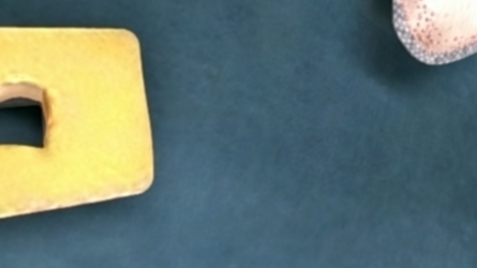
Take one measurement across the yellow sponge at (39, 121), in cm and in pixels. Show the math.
True size ≈ 6.9 cm
Edge pixels: (39, 28), (39, 210)
Apparent size = 210 − 28 = 182 px
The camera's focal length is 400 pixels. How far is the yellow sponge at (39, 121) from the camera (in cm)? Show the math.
Depth = focal length × true size / apparent size = 400 × 6.9 / 182 = 15.2 cm
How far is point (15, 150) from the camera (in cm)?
14.8
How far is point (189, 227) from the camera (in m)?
0.21
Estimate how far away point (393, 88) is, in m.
0.29
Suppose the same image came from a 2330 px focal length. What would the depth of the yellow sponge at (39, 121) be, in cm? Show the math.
Depth = focal length × true size / apparent size = 2330 × 6.9 / 182 = 88.3 cm
